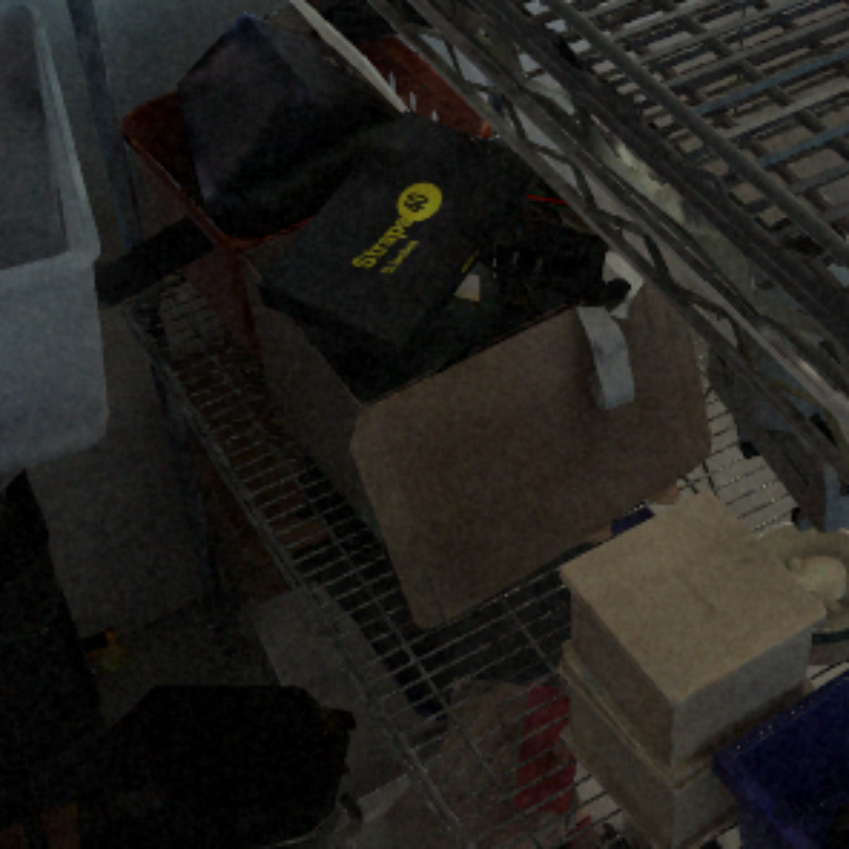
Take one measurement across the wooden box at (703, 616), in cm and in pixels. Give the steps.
Physical size: about 18.6 cm
Edge pixels: (592, 693), (779, 565)
Apparent size = sqrt((779 - 592)^2 + (693 - 565)^2) = 227 px
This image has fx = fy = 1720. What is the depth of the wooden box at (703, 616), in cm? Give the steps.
Distance = focal length * physical size / apparent size = 1720 * 18.6 / 227 = 140.9 cm
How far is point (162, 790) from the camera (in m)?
1.850
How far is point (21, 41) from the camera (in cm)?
181.3
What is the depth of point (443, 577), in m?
1.570
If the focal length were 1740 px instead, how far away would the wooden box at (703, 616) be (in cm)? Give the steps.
Distance = focal length * physical size / apparent size = 1740 * 18.6 / 227 = 142.6 cm
